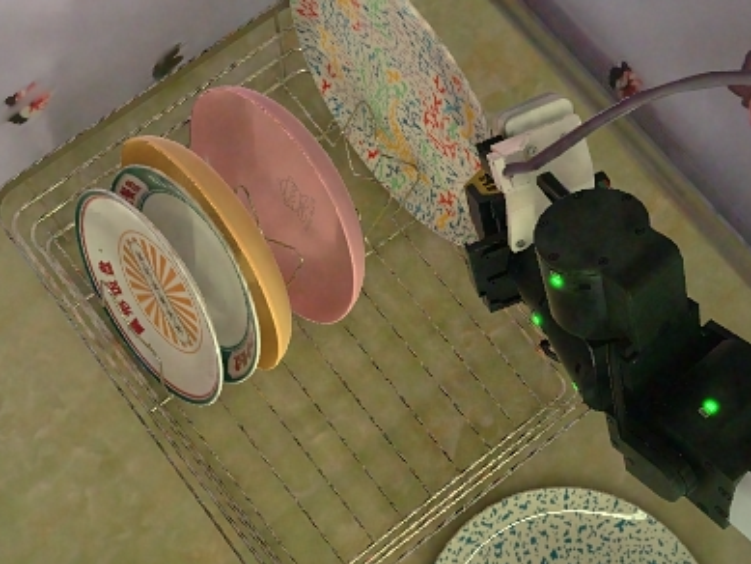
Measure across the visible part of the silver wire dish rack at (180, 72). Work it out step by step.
Physical size ≈ 28.7 cm
Edge pixels: (139, 419), (416, 219)
Apparent size = √((416 - 139)² + (419 - 219)²) = 342 px
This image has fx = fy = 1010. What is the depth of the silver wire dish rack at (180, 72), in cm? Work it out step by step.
Distance = focal length · physical size / apparent size = 1010 · 28.7 / 342 = 84.8 cm
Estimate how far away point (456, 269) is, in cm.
88.2
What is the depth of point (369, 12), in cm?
70.4
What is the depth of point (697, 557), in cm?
83.9
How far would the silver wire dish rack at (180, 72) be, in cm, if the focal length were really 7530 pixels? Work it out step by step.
Distance = focal length · physical size / apparent size = 7530 · 28.7 / 342 = 631.9 cm
